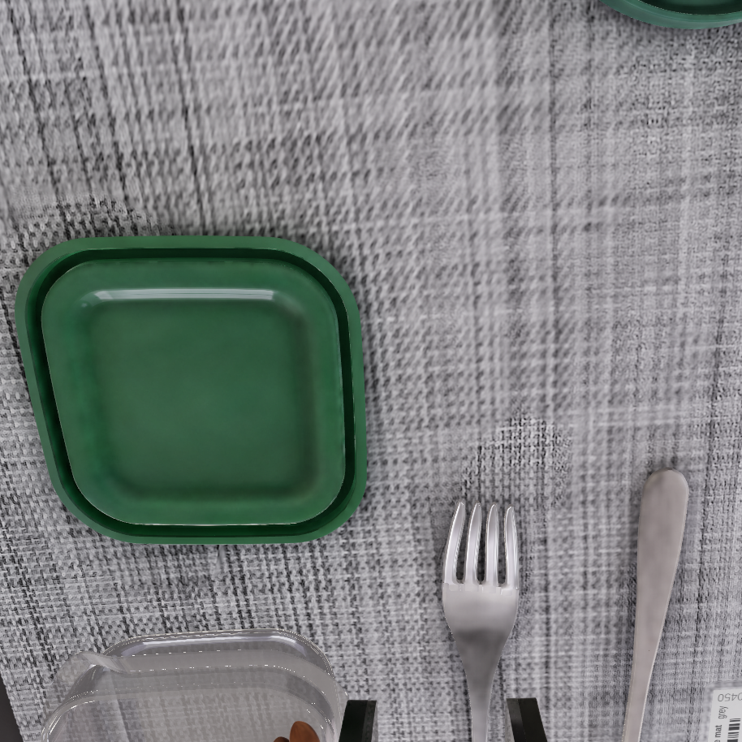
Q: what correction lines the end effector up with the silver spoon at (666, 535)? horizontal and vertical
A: Right: 67 mm; up: 33 mm.
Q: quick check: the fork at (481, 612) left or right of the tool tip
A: Right.
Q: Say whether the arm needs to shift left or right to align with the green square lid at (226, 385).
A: Left.
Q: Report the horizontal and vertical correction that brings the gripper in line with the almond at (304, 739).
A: Left: 44 mm; down: 41 mm.
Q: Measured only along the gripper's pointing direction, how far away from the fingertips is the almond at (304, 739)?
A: ~58 mm.
